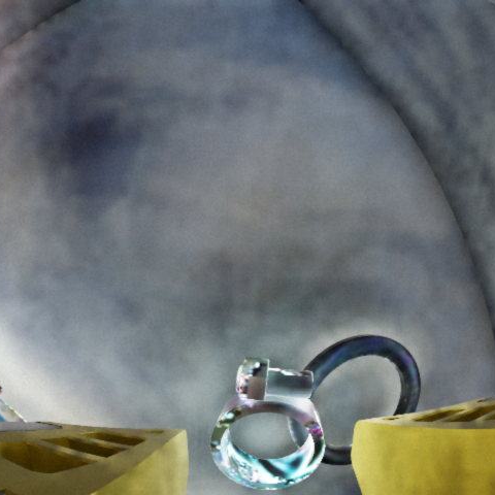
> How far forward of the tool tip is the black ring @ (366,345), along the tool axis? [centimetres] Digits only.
1.0
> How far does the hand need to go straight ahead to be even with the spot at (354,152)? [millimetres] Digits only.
13
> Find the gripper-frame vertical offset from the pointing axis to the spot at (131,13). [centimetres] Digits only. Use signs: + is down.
-16.6
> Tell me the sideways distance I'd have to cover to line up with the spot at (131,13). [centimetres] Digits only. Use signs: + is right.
-6.0
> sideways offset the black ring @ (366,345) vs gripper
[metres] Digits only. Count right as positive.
0.029
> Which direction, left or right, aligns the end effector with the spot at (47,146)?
left
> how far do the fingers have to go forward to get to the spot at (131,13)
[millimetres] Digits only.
12
